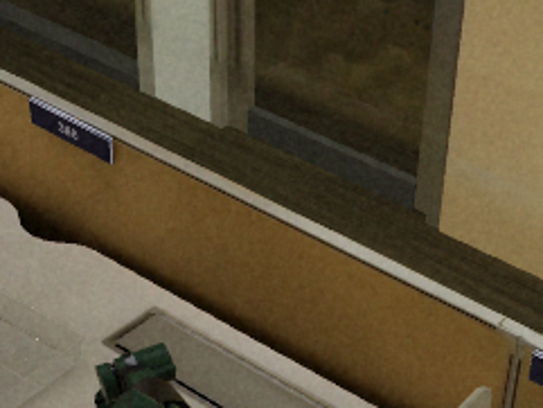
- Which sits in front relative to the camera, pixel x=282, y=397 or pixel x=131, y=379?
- pixel x=131, y=379
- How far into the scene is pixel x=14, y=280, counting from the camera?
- 2.36 meters
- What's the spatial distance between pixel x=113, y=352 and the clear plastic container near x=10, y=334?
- 0.18 meters
